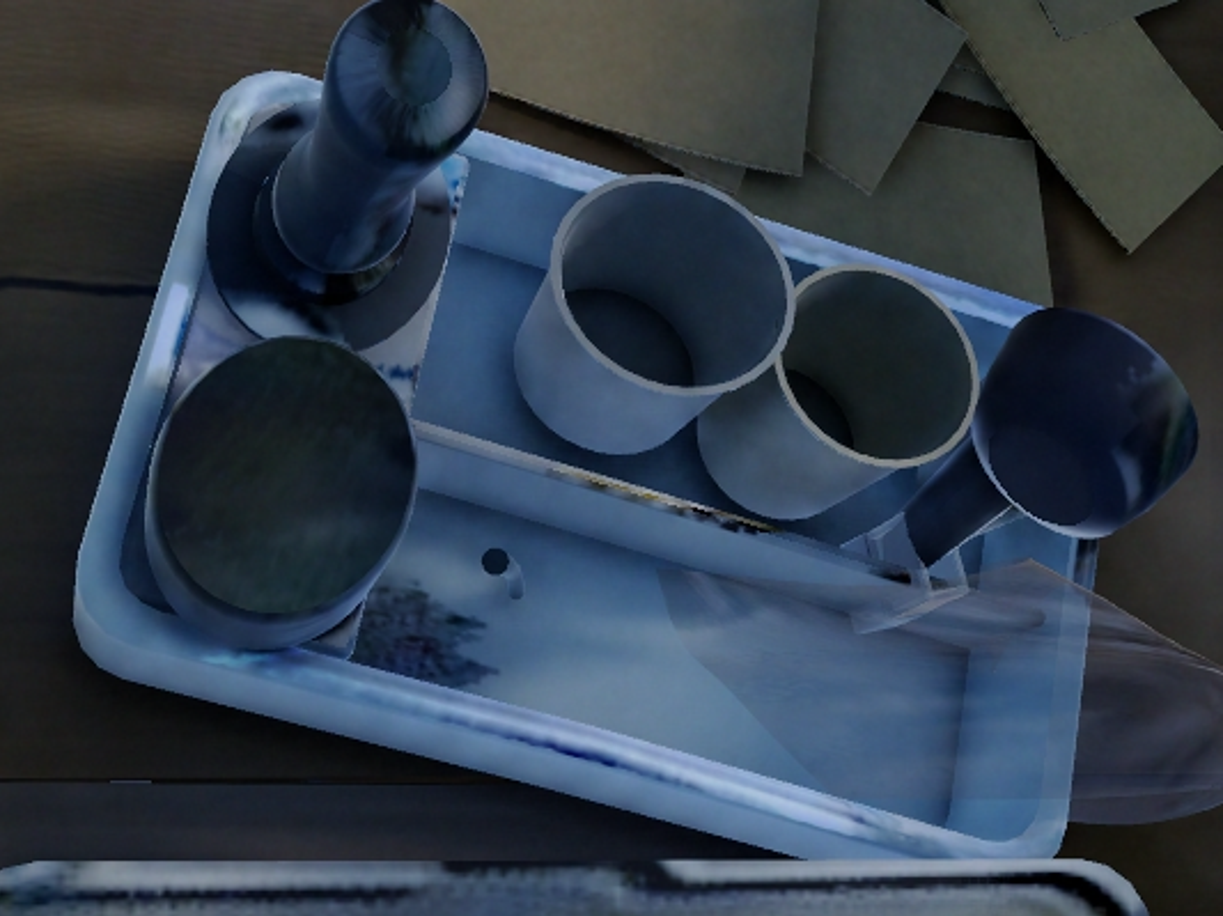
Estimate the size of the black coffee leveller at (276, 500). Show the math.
Actual size ≈ 7.0 cm
Opposite edges: (228, 644), (330, 339)
Size in the image = sqrt((330 - 228)^2 + (644 - 339)^2) = 322 px
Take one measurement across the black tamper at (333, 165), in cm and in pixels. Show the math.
Actual size ≈ 5.2 cm
Opposite edges: (242, 142), (449, 195)
Size in the image = sqrt((449 - 242)^2 + (195 - 142)^2) = 214 px
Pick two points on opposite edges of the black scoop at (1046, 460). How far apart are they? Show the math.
Actual size ≈ 3.9 cm
Opposite edges: (973, 414), (1135, 516)
Size in the image = sqrt((1135 - 973)^2 + (516 - 414)^2) = 191 px
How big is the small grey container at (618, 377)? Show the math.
Actual size ≈ 7.8 cm
Opposite edges: (520, 391), (761, 222)
Size in the image = sqrt((761 - 520)^2 + (391 - 222)^2) = 294 px
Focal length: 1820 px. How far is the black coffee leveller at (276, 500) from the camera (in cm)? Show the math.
Depth = focal length * actual size / size in the image = 1820 * 7.0 / 322 = 39.6 cm
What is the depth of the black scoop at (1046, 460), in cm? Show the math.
Depth = focal length * actual size / size in the image = 1820 * 3.9 / 191 = 37.2 cm
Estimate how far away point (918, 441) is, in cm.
46.2
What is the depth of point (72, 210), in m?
0.482
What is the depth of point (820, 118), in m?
0.540
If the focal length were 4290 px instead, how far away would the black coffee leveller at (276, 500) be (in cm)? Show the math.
Depth = focal length * actual size / size in the image = 4290 * 7.0 / 322 = 93.3 cm
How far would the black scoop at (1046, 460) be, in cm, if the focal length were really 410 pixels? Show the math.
Depth = focal length * actual size / size in the image = 410 * 3.9 / 191 = 8.4 cm
